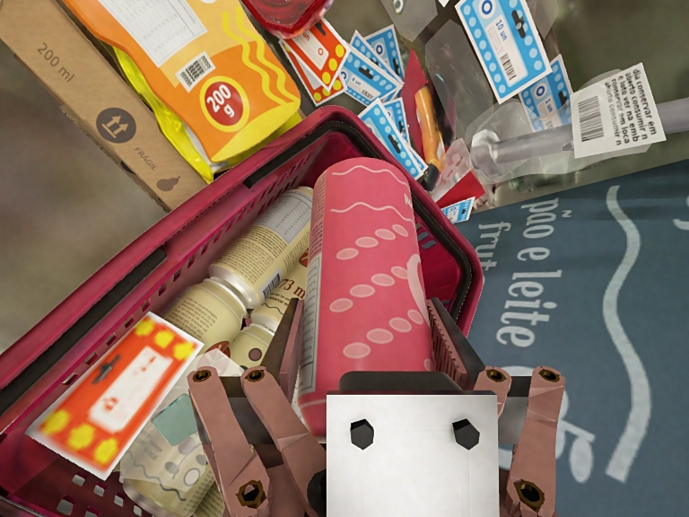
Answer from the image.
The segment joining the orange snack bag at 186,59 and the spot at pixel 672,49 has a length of 20.3 inches.
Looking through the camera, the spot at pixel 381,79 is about 15.4 inches away.
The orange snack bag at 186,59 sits 10.4 inches from the camera.
